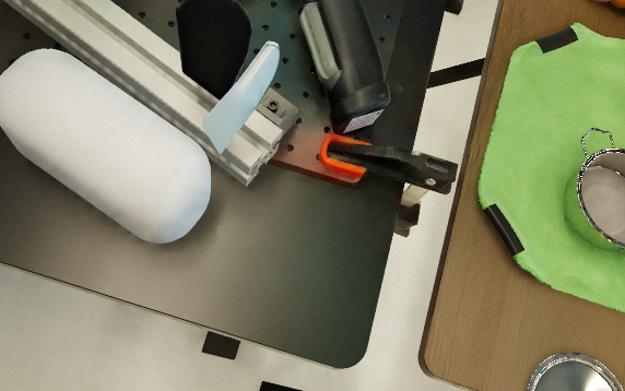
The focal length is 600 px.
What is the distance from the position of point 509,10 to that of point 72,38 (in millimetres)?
440

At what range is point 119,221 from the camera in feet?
1.354

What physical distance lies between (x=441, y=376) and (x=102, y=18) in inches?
15.31

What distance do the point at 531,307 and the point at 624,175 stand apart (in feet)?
0.564

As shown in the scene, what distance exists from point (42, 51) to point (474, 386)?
1.357 feet

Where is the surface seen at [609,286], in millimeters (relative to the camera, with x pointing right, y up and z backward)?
(270, -83, -546)

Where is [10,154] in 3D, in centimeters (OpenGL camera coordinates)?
(-22.9, 3.1, -45.2)

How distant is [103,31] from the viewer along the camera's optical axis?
455mm

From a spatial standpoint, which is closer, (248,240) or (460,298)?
(248,240)

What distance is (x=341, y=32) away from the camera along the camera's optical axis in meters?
0.465

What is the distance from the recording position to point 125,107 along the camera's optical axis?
384mm

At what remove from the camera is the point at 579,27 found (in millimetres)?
635

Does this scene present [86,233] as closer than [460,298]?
Yes

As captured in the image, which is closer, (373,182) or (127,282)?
(127,282)

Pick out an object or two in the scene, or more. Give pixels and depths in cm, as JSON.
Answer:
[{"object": "white rounded capsule", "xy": [62, 116], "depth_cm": 37.2}, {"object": "silver pot", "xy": [606, 204], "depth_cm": 57.3}, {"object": "black cylindrical handle", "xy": [331, 50], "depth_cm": 45.7}]

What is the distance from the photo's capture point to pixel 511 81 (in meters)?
0.600

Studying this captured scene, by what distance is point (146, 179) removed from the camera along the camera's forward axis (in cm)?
36.9

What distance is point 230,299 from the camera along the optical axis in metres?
0.445
